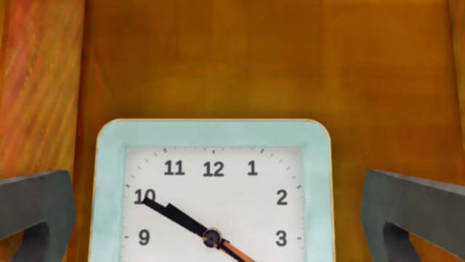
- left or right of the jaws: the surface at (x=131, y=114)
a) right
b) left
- b
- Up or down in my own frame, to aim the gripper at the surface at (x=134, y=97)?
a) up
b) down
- a
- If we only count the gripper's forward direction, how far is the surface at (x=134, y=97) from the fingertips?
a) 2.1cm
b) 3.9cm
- b
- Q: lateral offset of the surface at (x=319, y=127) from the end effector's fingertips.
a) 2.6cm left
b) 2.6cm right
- b
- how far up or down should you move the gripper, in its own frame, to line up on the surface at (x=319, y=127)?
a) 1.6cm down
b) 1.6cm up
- b
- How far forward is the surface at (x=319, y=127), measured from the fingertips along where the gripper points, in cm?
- 0.6cm
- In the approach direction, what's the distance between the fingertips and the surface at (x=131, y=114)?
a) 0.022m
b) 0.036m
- b
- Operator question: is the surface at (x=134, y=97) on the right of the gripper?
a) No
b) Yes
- a
